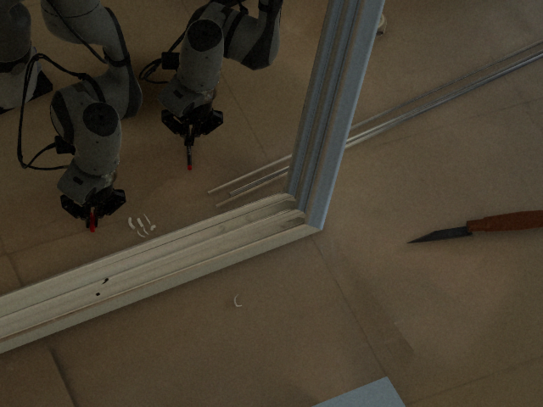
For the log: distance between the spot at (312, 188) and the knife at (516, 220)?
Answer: 0.47 metres
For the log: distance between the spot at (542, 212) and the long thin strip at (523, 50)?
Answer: 0.47 metres
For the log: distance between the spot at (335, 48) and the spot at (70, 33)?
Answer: 0.49 metres
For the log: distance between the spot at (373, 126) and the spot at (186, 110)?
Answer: 0.49 metres
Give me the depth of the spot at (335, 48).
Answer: 3.54 metres
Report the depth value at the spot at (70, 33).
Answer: 3.55 metres
